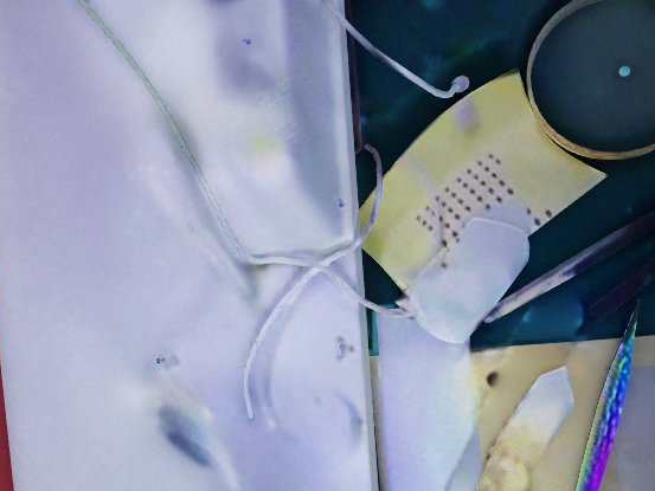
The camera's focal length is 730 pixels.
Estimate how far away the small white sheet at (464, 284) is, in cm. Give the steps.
Real span ~ 7.2 cm
Edges: (423, 328), (517, 230)
Span in the image = sqrt((517 - 423)**2 + (328 - 230)**2) = 136 px
Distance from the camera = focal length * real span / span in the image = 730 * 7.2 / 136 = 38.6 cm
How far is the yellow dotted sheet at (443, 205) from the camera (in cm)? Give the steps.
Real span ~ 10.9 cm
Edges: (374, 259), (543, 130)
Span in the image = sqrt((543 - 374)**2 + (259 - 130)**2) = 213 px
Distance from the camera = focal length * real span / span in the image = 730 * 10.9 / 213 = 37.4 cm
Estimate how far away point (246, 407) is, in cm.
34.4
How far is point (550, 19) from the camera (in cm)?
37.1
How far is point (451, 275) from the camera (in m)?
0.393
